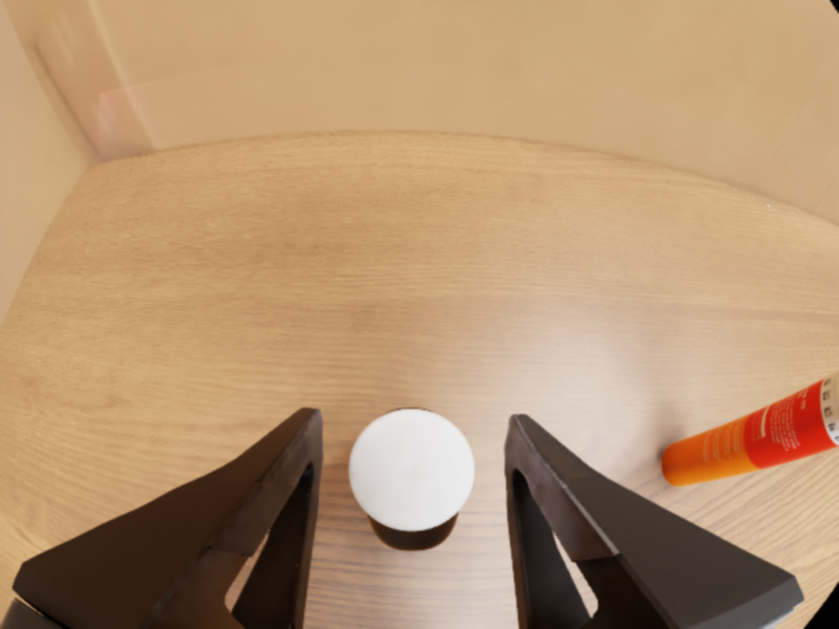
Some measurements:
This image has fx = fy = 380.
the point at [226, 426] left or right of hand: Left
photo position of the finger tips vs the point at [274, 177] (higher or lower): Lower
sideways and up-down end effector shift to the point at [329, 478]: 44 mm to the left, then 84 mm down
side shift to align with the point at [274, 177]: 115 mm to the left
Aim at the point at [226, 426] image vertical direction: Down
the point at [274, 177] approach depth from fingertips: 227 mm
